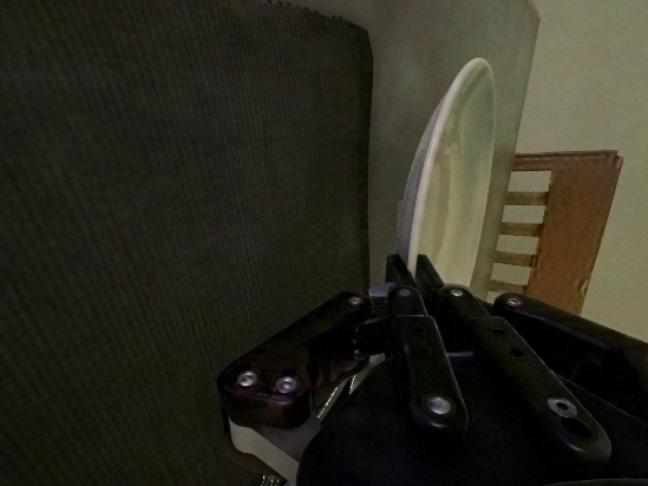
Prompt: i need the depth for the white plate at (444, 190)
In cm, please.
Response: About 22.5 centimeters.

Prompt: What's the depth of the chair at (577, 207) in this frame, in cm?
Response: Approximately 58.9 centimeters.

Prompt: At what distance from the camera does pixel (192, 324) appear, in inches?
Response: Maybe 6.3 inches.

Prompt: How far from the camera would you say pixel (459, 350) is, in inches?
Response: Looks like 4.2 inches.

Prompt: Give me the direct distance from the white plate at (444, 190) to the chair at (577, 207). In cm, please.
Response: 51.8 centimeters

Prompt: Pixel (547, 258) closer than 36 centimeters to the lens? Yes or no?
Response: no

